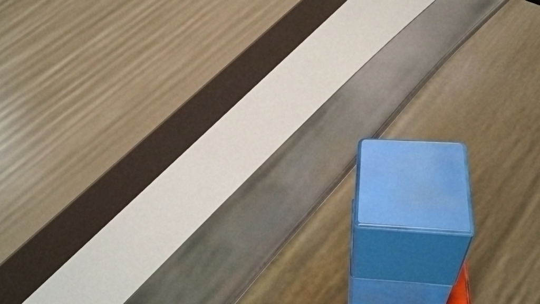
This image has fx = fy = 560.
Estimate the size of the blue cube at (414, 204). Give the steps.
True span ≈ 4.0 cm
Opposite edges: (411, 282), (417, 140)
Apparent span = √((417 − 411)² + (282 − 140)²) = 142 px
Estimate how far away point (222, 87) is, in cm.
14.1
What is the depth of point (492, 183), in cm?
26.2
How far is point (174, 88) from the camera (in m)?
0.136
